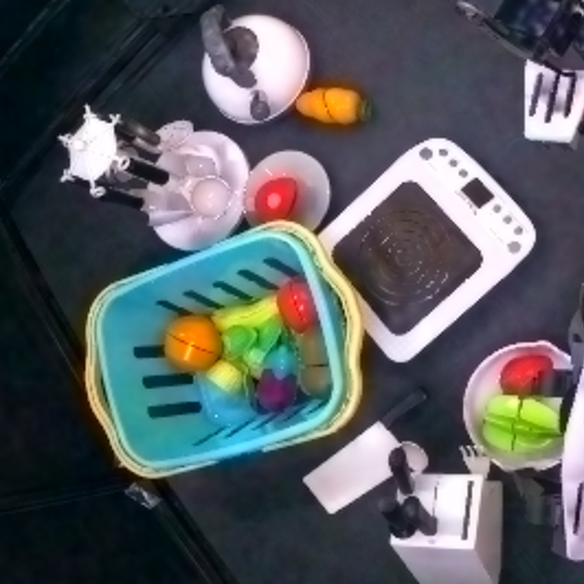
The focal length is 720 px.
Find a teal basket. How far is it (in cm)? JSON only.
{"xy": [132, 308], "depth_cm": 68.1}
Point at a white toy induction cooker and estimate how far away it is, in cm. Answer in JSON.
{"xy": [411, 288], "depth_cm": 66.3}
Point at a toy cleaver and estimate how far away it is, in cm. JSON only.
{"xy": [363, 462], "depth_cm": 67.8}
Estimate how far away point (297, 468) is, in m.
0.704
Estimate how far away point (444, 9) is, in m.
0.739
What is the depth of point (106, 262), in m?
0.823
